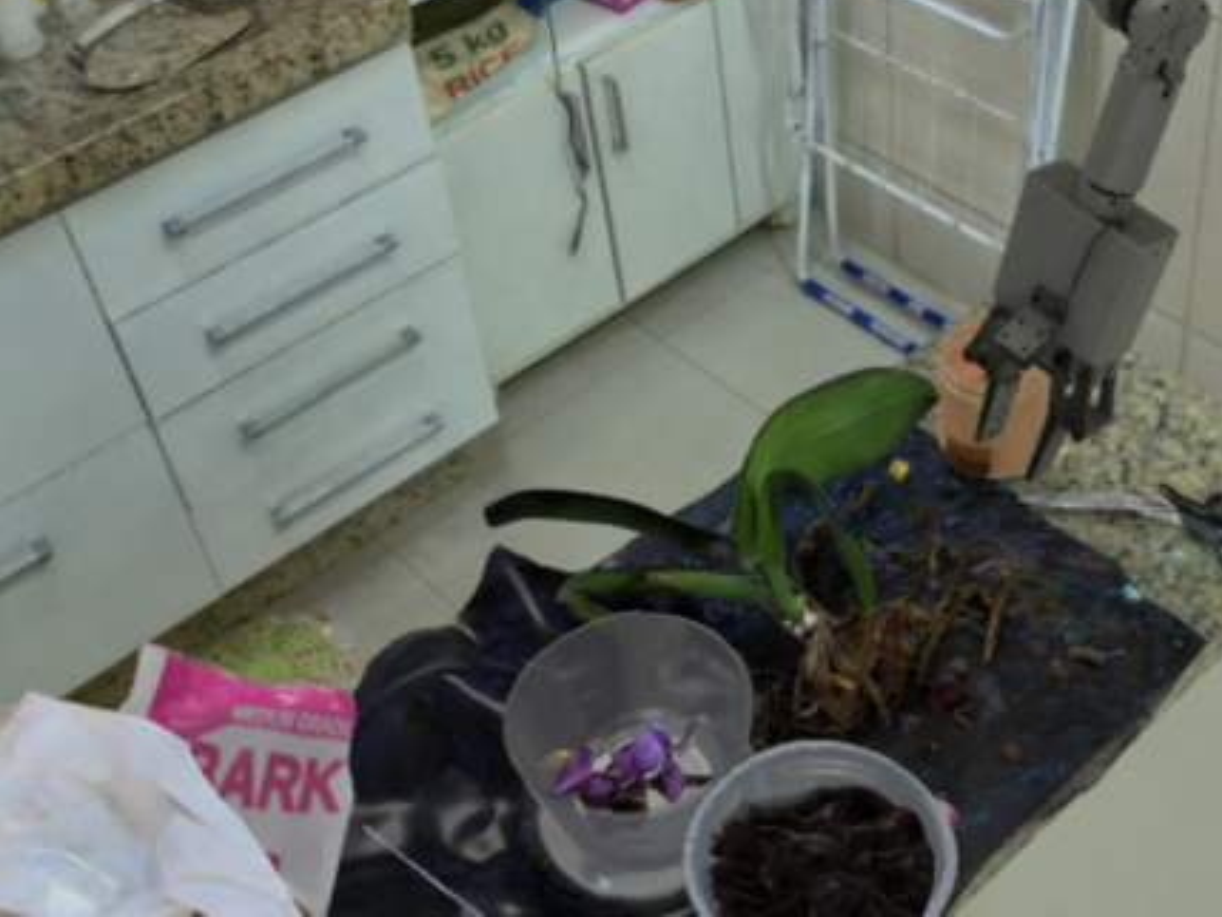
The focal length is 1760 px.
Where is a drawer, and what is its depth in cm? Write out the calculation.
Location: (220, 308)
Endpoints: (130, 372), (452, 202)
Size in the image = √((452 − 130)² + (372 − 202)²) = 364 px
True size ≈ 47.5 cm
Depth = focal length × true size ÷ size in the image = 1760 × 47.5 ÷ 364 = 229.7 cm
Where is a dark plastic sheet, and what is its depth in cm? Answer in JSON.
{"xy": [1029, 787], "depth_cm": 110.0}
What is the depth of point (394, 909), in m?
1.026
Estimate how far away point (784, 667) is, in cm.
117.4
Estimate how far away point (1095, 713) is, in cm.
113.9
